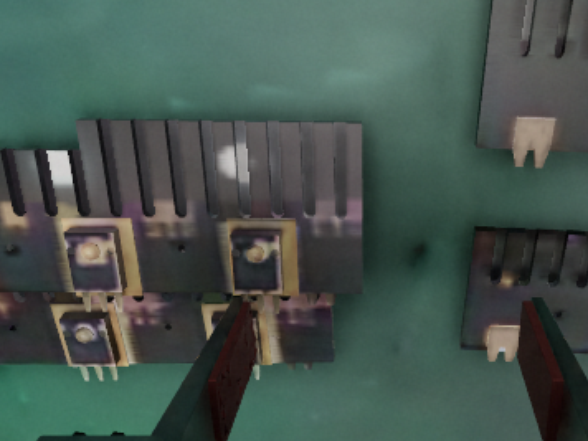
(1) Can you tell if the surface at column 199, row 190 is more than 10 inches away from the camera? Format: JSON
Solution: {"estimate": false}
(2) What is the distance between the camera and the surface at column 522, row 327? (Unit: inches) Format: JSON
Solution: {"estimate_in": 7.4}
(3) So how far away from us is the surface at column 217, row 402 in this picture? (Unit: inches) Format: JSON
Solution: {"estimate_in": 6.5}
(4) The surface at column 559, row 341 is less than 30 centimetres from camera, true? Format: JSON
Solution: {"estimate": true}
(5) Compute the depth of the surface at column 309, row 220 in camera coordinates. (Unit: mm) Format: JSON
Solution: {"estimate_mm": 214}
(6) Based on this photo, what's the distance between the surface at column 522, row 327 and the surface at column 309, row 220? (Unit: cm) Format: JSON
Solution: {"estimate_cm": 7.7}
